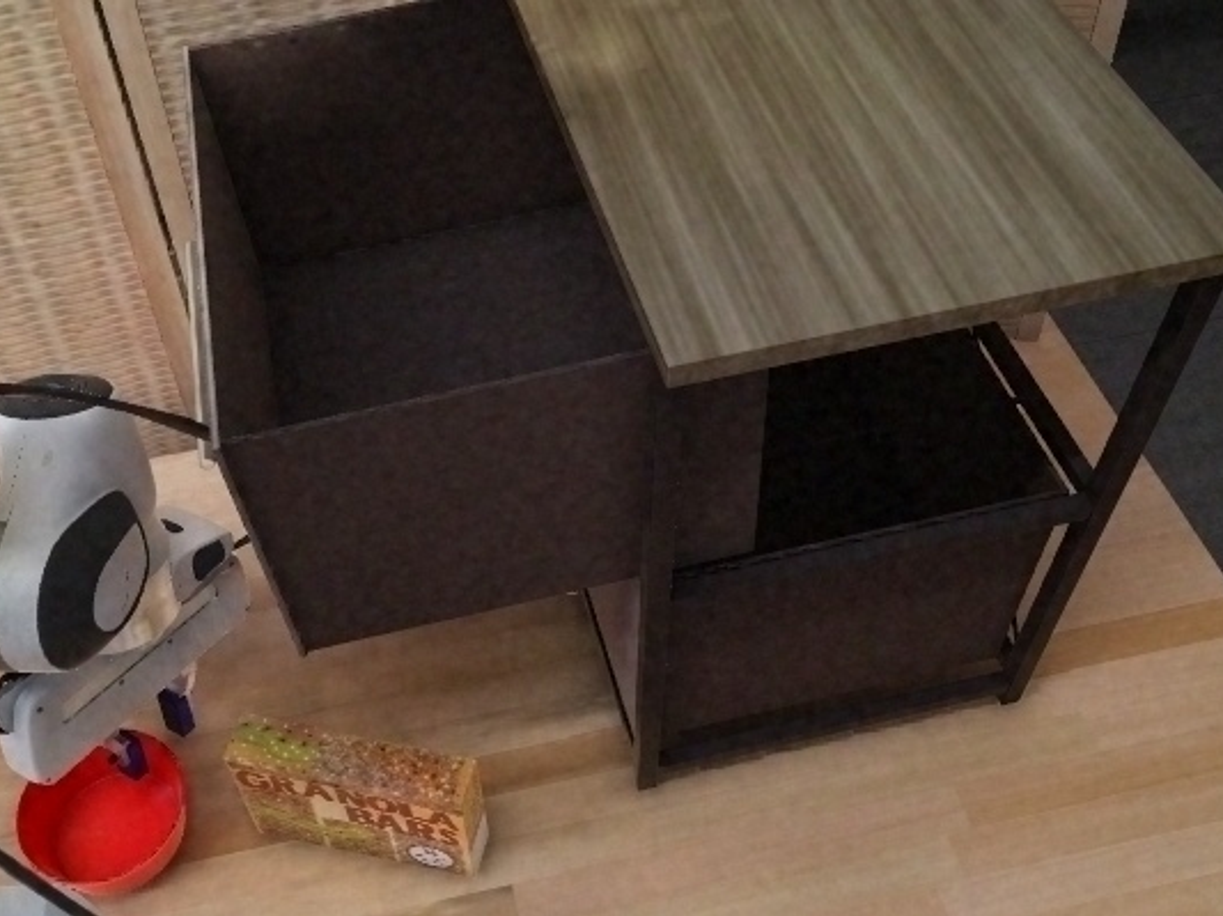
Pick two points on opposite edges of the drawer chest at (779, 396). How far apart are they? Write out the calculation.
Physical size ≈ 53.1 cm
Opposite edges: (195, 396), (1169, 396)
Size in pixels = 1169 - 195 = 974 px
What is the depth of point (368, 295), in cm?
96.5
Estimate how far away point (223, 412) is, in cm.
66.6
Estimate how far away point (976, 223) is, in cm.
65.6
